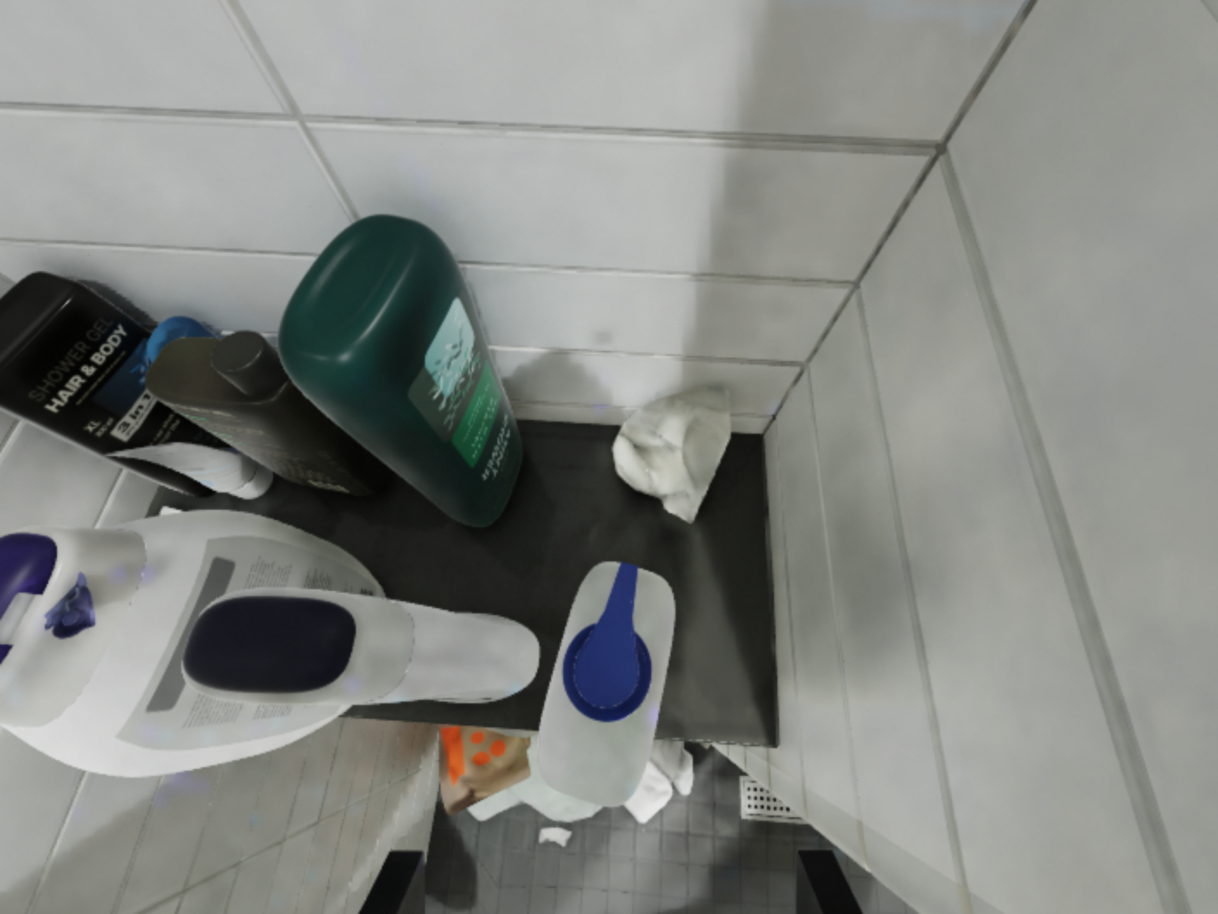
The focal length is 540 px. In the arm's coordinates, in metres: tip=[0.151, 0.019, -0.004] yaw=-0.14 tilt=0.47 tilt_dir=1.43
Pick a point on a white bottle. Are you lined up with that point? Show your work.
White bottle: at (462, 662)
Going straight down, the gripper lands at: (614, 778)
Offset right in the image ≈ -0.053 m
Offset up in the image ≈ 0.038 m
Image right, in the arm's axes = (cos(yaw), sin(yaw)) = (cos(-0.14), sin(-0.14)) = (0.990, -0.140)
Image up, in the arm's axes = (-sin(yaw), cos(yaw)) = (0.140, 0.990)
Move = offset right * image right + offset up * image up = -0.053 * (0.990, -0.140) + 0.038 * (0.140, 0.990) = (-0.047, 0.045) m
Goal = tip + move = (0.151, 0.019) + (-0.047, 0.045) = (0.104, 0.064) m
Distance to move = sqrt((-0.047)^2 + 0.045^2) = 0.065 m
Lined up (within 0.02 m)? 0.065 >= 0.02, so no
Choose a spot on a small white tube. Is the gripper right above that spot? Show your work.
Small white tube: at (232, 472)
Going straight down, the gripper lands at: (614, 778)
Offset right in the image ≈ -0.255 m
Offset up in the image ≈ 0.153 m
Image right, in the arm's axes = (cos(yaw), sin(yaw)) = (cos(-0.14), sin(-0.14)) = (0.990, -0.140)
Image up, in the arm's axes = (-sin(yaw), cos(yaw)) = (0.140, 0.990)
Move = offset right * image right + offset up * image up = -0.255 * (0.990, -0.140) + 0.153 * (0.140, 0.990) = (-0.231, 0.187) m
Goal = tip + move = (0.151, 0.019) + (-0.231, 0.187) = (-0.080, 0.206) m
Distance to move = sqrt((-0.231)^2 + 0.187^2) = 0.297 m
Lined up (within 0.02 m)? 0.297 >= 0.02, so no
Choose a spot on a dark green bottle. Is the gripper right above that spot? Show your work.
Dark green bottle: at (403, 363)
Going straight down, the gripper lands at: (614, 778)
Offset right in the image ≈ -0.079 m
Offset up in the image ≈ 0.139 m
Image right, in the arm's axes = (cos(yaw), sin(yaw)) = (cos(-0.14), sin(-0.14)) = (0.990, -0.140)
Image up, in the arm's axes = (-sin(yaw), cos(yaw)) = (0.140, 0.990)
Move = offset right * image right + offset up * image up = -0.079 * (0.990, -0.140) + 0.139 * (0.140, 0.990) = (-0.059, 0.149) m
Goal = tip + move = (0.151, 0.019) + (-0.059, 0.149) = (0.092, 0.168) m
Distance to move = sqrt((-0.059)^2 + 0.149^2) = 0.160 m
Lined up (within 0.02 m)? 0.160 >= 0.02, so no
